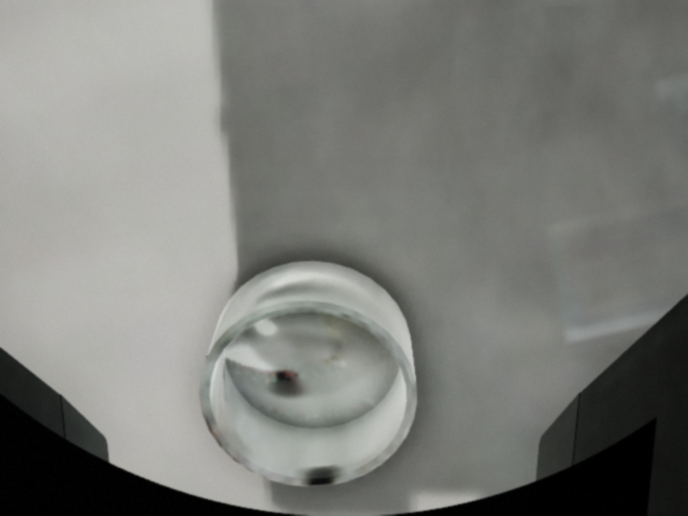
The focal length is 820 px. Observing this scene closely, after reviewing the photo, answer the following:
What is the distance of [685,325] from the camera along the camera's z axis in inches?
2.51

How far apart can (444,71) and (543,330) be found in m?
0.044

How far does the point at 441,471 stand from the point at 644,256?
49 mm

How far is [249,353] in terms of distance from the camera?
0.128 meters

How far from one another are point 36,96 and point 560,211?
0.253 feet

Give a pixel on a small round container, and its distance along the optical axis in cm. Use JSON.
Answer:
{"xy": [321, 389], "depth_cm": 13.0}

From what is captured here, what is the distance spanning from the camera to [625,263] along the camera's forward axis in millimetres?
124

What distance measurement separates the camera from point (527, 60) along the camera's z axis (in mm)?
112

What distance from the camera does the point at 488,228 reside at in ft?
0.400

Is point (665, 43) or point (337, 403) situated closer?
point (665, 43)

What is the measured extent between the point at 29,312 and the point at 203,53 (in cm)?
5.0

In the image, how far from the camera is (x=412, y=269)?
0.409ft

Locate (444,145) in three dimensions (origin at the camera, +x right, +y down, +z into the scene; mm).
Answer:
(14, -16, 117)

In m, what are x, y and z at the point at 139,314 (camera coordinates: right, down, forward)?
(-0.032, 0.009, 0.129)

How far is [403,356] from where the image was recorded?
11.3 cm

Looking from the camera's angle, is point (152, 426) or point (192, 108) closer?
point (192, 108)

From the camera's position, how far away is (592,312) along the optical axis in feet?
0.417
